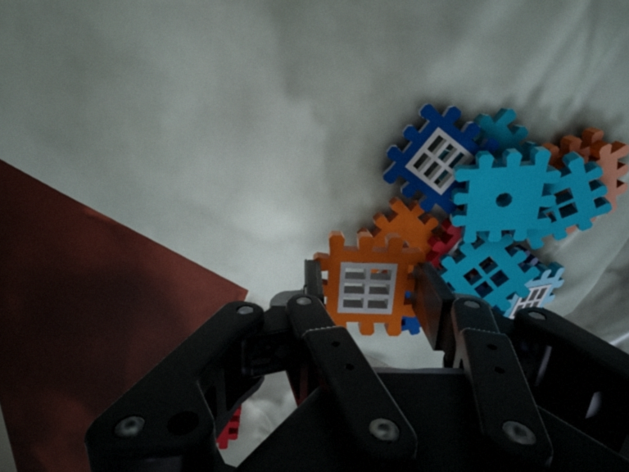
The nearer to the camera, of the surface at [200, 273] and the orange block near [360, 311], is the orange block near [360, 311].
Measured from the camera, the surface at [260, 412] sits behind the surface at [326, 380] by 0.189 metres.
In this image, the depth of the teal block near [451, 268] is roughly 0.210 metres.
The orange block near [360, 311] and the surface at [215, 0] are 0.149 metres apart.
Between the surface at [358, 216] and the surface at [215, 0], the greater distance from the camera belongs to the surface at [358, 216].
